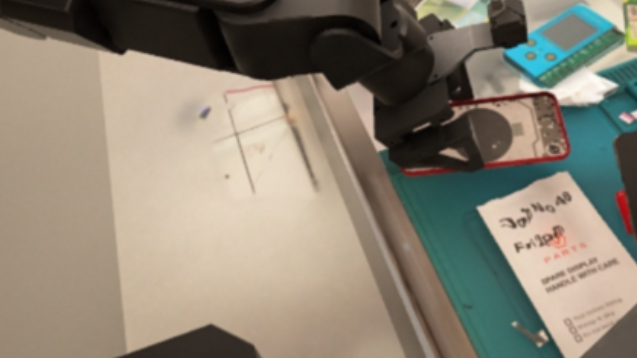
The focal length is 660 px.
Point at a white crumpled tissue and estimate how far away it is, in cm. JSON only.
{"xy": [581, 83], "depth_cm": 64.9}
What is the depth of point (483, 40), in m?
0.481
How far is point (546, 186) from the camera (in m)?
0.578
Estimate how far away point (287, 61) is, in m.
0.463
